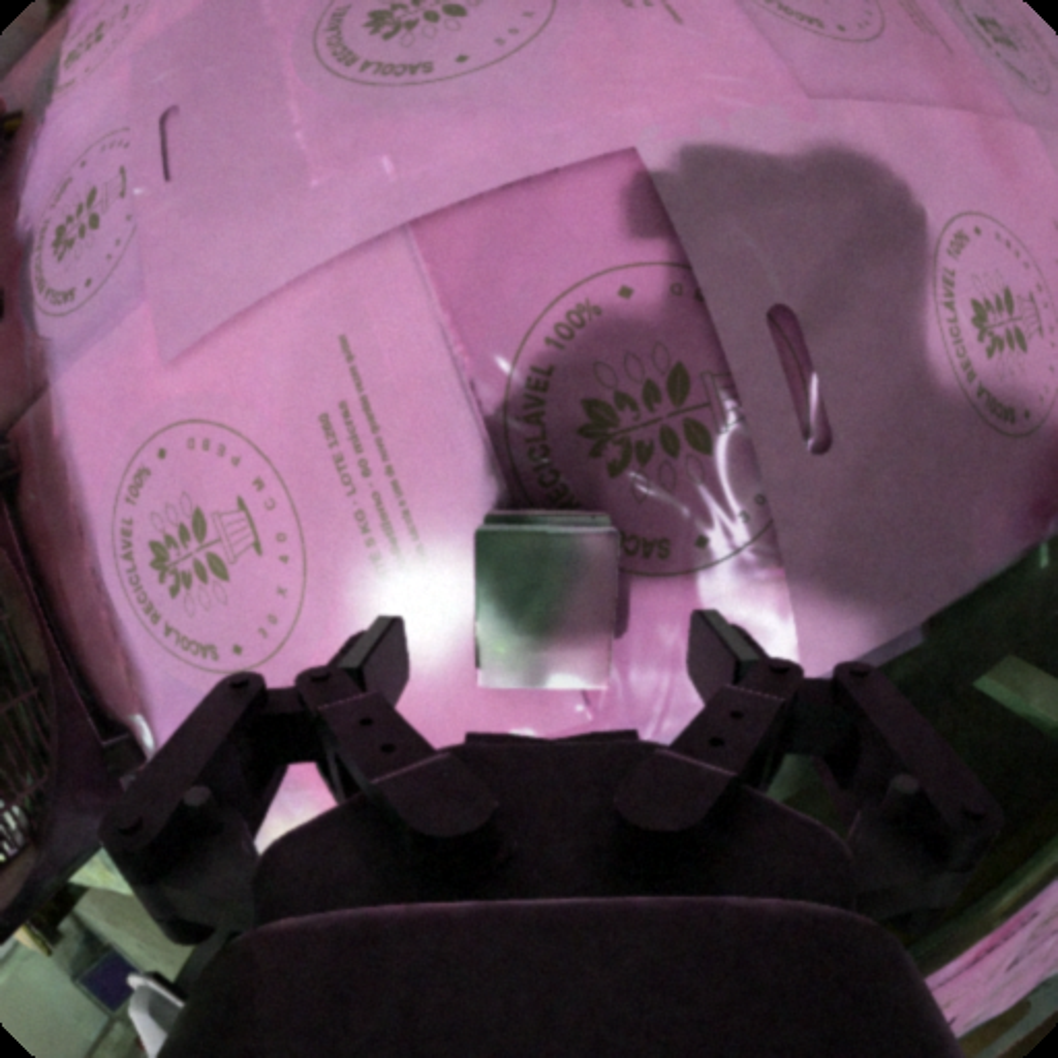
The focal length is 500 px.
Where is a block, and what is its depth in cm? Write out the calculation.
Position in the image: (546, 579)
Opposite edges: (473, 605), (615, 608)
Apparent size = √((615 - 473)² + (608 - 605)²) = 142 px
True size ≈ 6.0 cm
Distance from the camera = focal length × true size / apparent size = 500 × 6.0 / 142 = 21.1 cm
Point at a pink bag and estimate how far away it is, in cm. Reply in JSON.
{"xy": [899, 538], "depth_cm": 22.8}
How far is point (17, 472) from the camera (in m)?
0.236
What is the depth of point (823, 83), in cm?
18.3
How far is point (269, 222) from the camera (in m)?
0.209
